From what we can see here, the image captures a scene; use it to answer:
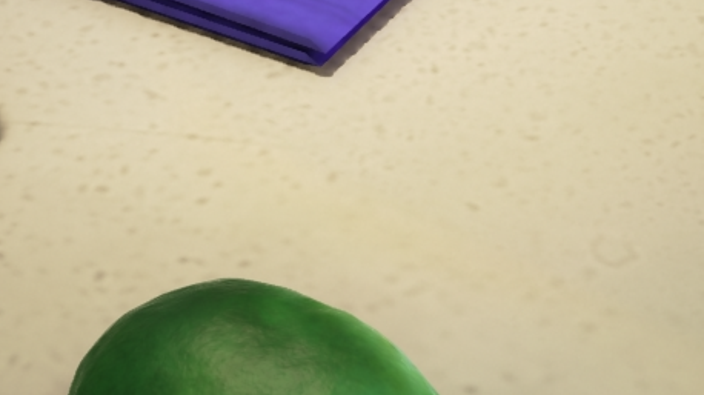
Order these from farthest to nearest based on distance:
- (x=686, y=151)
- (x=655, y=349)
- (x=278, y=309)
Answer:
1. (x=686, y=151)
2. (x=655, y=349)
3. (x=278, y=309)

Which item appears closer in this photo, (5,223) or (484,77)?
(5,223)

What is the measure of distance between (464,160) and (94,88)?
0.107 meters

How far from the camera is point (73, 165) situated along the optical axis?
18.83 inches

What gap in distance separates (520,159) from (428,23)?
68 mm

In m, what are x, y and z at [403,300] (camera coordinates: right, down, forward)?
(0.012, 0.025, 0.437)

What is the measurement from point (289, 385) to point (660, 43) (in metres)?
0.233

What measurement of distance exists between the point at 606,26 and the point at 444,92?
5.8 cm

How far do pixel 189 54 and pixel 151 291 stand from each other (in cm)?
10.1

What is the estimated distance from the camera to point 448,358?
42.2 centimetres

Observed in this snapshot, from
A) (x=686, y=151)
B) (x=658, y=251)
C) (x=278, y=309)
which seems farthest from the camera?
(x=686, y=151)

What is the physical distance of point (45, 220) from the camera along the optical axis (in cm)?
46.1

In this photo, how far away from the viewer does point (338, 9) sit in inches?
20.45

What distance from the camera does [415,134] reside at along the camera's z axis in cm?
48.9

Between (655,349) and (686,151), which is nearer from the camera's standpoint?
(655,349)

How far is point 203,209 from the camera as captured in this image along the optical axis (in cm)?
46.4

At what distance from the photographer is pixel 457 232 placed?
457 millimetres

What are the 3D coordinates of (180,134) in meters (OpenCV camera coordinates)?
(-0.046, -0.017, 0.489)

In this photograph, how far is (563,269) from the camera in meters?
0.446

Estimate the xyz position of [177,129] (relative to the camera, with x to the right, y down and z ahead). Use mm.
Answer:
(-47, -18, 490)

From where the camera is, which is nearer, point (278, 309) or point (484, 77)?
point (278, 309)

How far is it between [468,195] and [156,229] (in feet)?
0.264

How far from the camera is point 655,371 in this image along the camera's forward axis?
419mm
